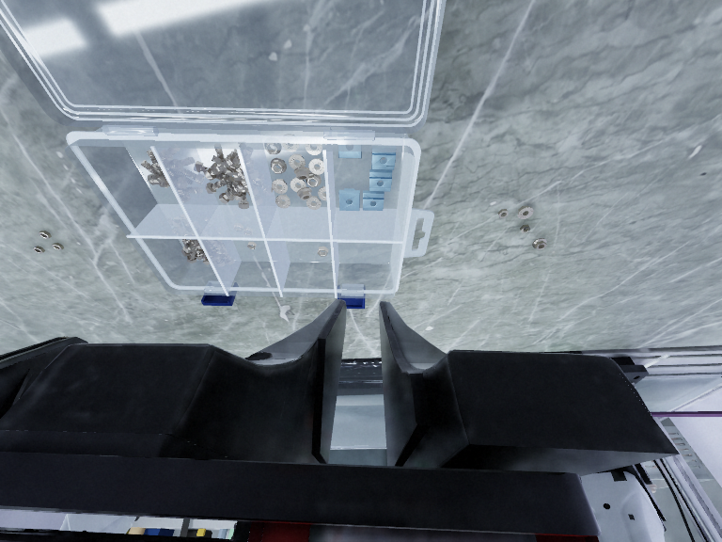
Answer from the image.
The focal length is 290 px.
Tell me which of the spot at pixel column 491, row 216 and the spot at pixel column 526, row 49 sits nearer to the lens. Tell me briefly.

Should be the spot at pixel column 526, row 49.

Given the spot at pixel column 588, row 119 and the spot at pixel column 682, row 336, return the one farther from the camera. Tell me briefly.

Looks like the spot at pixel column 682, row 336.

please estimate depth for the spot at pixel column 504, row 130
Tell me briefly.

19.0 cm or so.

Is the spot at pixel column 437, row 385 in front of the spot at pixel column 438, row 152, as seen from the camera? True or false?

True

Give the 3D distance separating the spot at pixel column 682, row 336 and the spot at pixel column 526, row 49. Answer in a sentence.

It's about 42.8 cm.

